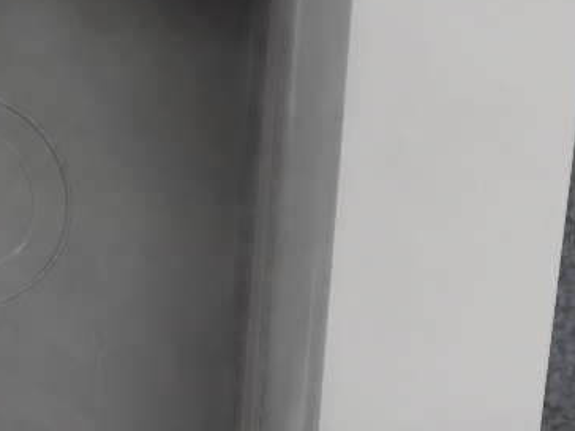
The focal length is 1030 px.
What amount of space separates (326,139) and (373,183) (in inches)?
0.57

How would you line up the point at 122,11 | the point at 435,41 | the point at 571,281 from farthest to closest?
1. the point at 571,281
2. the point at 122,11
3. the point at 435,41

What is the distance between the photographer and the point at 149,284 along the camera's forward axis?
27.7cm

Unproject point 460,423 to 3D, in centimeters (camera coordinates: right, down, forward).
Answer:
(3.6, 4.3, 21.4)

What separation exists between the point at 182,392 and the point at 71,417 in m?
0.03

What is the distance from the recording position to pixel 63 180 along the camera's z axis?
10.73 inches

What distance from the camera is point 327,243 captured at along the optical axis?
204 millimetres

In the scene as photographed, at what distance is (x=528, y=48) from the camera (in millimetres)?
202

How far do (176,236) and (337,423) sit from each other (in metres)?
0.08

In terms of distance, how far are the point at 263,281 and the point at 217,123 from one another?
0.07 m

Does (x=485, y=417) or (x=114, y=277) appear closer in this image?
(x=485, y=417)

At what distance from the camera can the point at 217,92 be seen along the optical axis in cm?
26.8

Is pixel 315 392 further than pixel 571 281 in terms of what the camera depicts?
No

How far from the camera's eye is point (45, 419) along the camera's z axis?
0.929 feet

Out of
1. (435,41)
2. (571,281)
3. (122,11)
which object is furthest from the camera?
(571,281)

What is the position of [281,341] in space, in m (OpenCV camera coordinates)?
(-0.001, 0.025, 0.206)

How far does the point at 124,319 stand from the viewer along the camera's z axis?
27.8cm

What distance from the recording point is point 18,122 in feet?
0.89

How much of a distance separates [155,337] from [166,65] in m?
0.07

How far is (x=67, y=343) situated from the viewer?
280 mm

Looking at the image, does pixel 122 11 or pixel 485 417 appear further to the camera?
pixel 122 11

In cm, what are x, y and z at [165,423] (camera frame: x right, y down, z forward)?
(-3.4, 5.7, 28.3)

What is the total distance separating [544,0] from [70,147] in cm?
13.0
